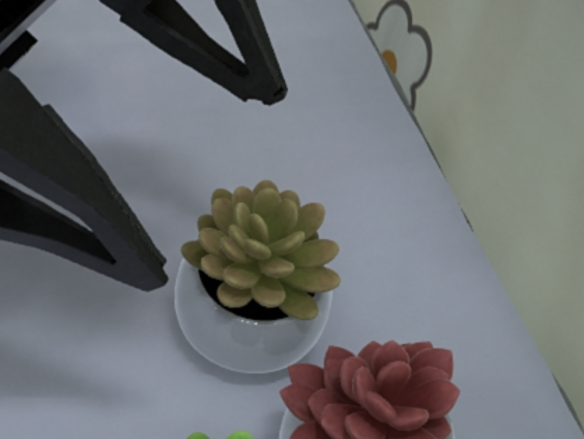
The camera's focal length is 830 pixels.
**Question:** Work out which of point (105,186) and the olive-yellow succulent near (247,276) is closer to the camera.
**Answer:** Point (105,186).

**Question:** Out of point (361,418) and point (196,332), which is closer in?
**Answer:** Point (361,418).

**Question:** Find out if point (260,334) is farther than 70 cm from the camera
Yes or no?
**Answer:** No.

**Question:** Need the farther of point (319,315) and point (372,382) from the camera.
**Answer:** Point (319,315).

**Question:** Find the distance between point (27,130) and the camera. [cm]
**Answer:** 20.9 cm.

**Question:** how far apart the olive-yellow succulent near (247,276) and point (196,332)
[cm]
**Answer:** 3.7 cm.

